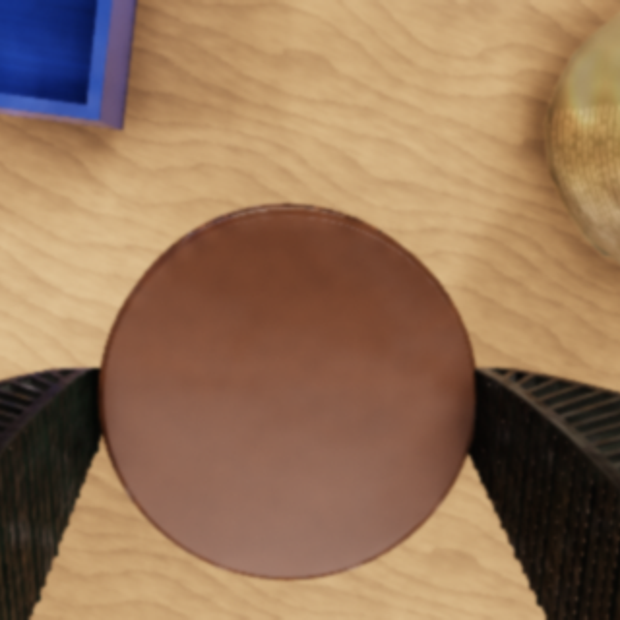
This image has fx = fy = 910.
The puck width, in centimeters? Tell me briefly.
About 5.9 centimeters, judging by the image.
